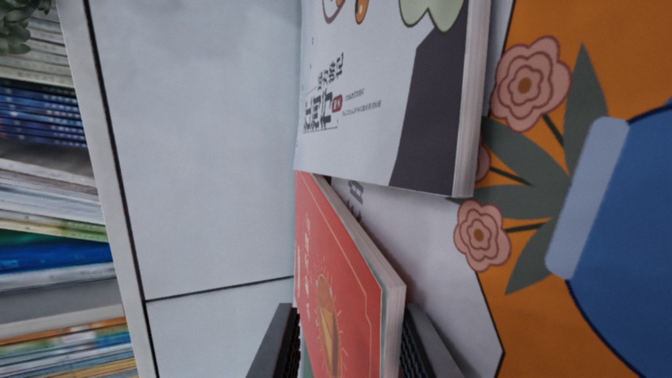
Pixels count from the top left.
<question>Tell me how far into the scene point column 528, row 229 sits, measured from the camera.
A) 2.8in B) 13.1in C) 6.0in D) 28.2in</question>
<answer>A) 2.8in</answer>
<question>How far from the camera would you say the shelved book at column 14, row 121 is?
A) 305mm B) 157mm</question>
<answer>A) 305mm</answer>
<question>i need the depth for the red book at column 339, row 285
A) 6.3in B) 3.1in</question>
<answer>A) 6.3in</answer>
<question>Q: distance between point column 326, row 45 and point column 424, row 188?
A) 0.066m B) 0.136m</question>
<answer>B) 0.136m</answer>
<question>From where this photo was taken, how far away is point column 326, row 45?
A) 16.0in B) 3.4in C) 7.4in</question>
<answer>C) 7.4in</answer>
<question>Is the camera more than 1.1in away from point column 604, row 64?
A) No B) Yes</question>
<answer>B) Yes</answer>
